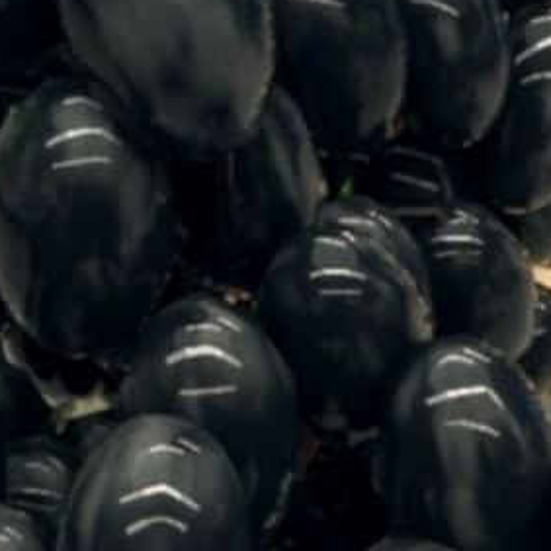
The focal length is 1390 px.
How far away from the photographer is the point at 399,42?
0.168m

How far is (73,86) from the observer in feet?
0.435

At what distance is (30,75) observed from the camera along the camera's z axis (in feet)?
0.469

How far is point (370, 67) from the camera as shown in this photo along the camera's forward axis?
16.5 cm

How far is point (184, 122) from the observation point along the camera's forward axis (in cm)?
12.6

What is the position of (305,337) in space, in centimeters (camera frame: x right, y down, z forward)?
(0.3, 0.6, 14.2)

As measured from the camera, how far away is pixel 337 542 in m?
0.176

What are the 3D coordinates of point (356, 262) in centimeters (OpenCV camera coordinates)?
(0.8, -0.1, 14.2)

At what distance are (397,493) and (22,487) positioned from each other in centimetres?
4.8

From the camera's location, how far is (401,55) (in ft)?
0.553

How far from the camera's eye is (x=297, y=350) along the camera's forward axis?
143mm

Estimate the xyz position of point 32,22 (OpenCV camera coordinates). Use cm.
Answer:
(-2.3, -2.4, 13.4)

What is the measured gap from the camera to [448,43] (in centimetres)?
18.0
